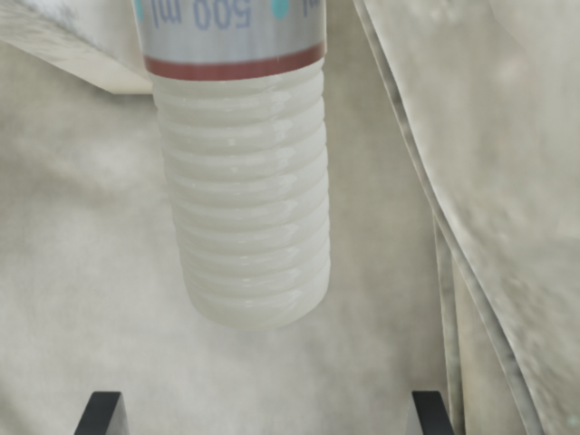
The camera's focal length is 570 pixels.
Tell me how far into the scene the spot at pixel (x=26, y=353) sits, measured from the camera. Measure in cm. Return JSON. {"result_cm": 24.6}
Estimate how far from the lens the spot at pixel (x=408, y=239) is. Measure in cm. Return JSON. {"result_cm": 23.8}
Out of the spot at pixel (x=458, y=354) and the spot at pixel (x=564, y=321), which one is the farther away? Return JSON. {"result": "spot at pixel (x=458, y=354)"}
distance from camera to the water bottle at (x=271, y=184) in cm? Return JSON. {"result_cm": 18.6}
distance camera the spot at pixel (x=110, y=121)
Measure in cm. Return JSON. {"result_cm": 24.9}
